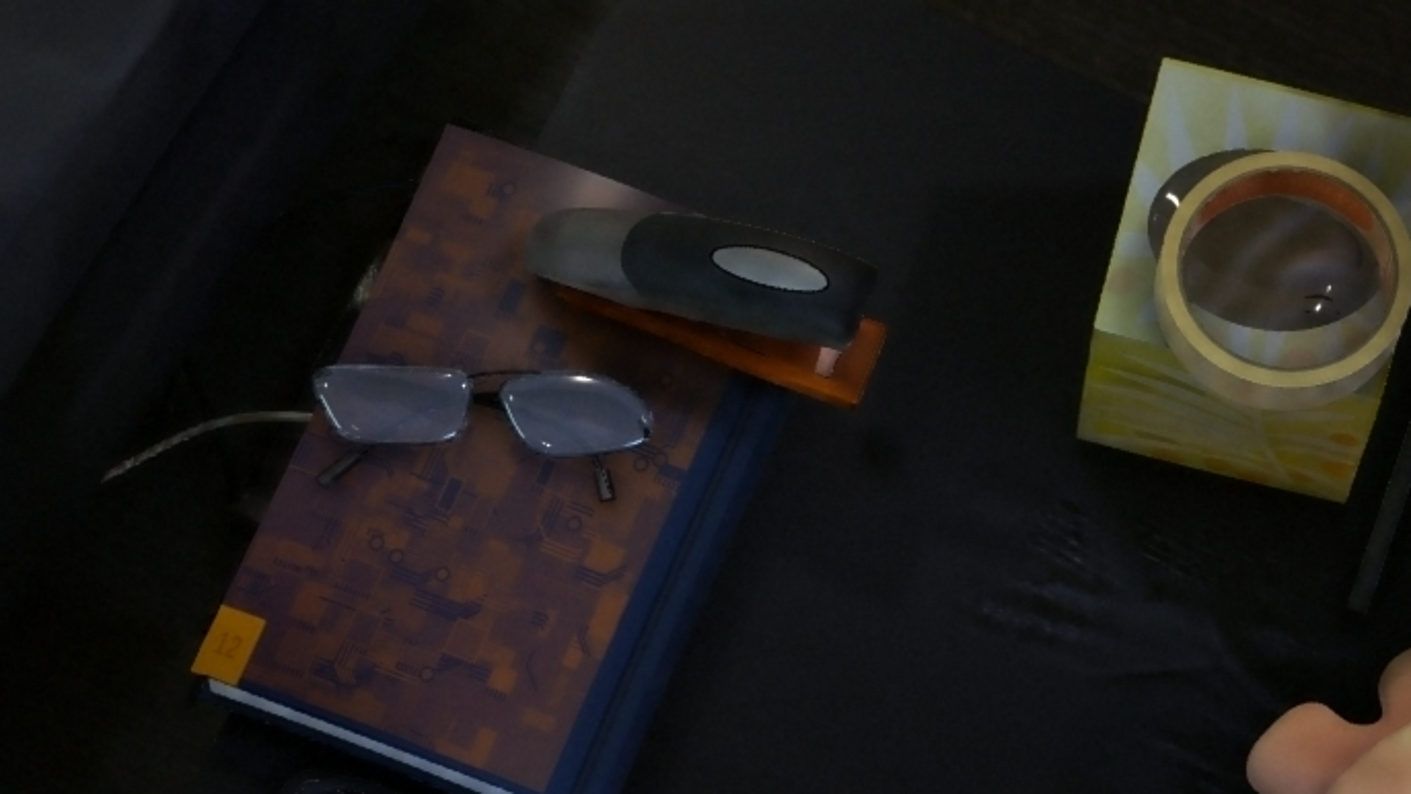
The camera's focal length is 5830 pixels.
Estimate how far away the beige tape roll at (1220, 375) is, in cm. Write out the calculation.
Physical span ~ 9.7 cm
Edges: (1242, 405), (1324, 158)
Span in pixels = sqrt((1324 - 1242)**2 + (405 - 158)**2) = 260 px
Depth = focal length * physical span / span in pixels = 5830 * 9.7 / 260 = 217.5 cm
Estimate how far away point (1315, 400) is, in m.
2.137
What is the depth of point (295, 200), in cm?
309.3
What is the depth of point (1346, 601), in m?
2.260
